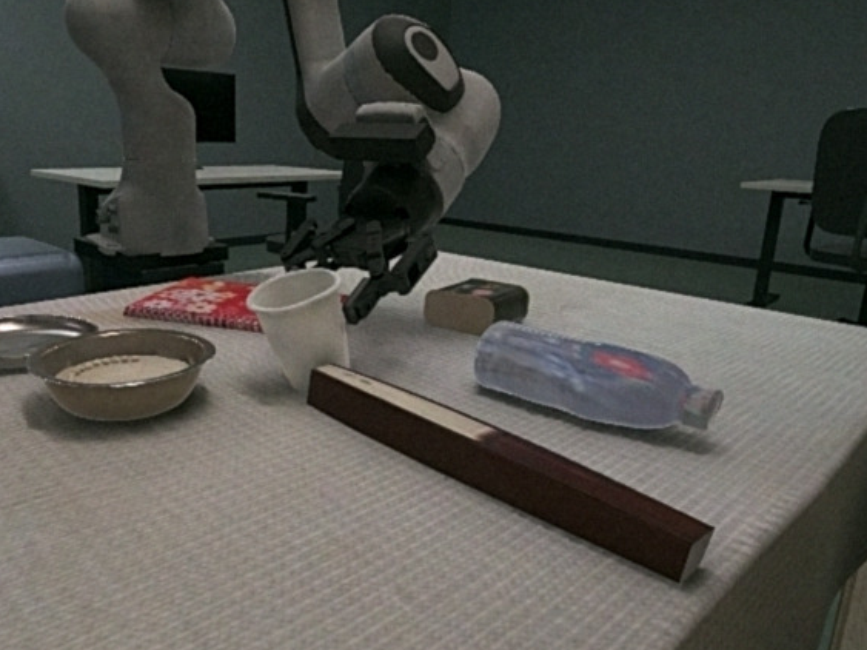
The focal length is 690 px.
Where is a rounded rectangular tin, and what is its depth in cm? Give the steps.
Location: (451, 305)
Endpoints: (425, 298), (526, 315)
Size in the image = √((526 − 425)² + (315 − 298)²) = 102 px
True size ≈ 12.1 cm
Distance = focal length × true size / size in the image = 690 × 12.1 / 102 = 81.9 cm
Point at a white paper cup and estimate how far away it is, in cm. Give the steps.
Location: (290, 328)
Endpoints: (270, 344), (341, 305)
Size in the image = √((341 − 270)² + (344 − 305)²) = 81 px
True size ≈ 6.5 cm
Distance = focal length × true size / size in the image = 690 × 6.5 / 81 = 55.4 cm
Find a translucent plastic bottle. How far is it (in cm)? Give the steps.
Location: (570, 387)
Endpoints: (475, 350), (683, 402)
Size in the image = √((683 − 475)² + (402 − 350)²) = 214 px
True size ≈ 15.6 cm
Distance = focal length × true size / size in the image = 690 × 15.6 / 214 = 50.3 cm
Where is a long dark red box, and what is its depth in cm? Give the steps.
Location: (544, 487)
Endpoints: (491, 497), (520, 436)
Size in the image = √((520 − 491)² + (497 − 436)²) = 68 px
True size ≈ 4.1 cm
Distance = focal length × true size / size in the image = 690 × 4.1 / 68 = 41.6 cm
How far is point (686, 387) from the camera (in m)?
0.486
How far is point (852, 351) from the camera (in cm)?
71.9
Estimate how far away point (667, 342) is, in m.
0.732
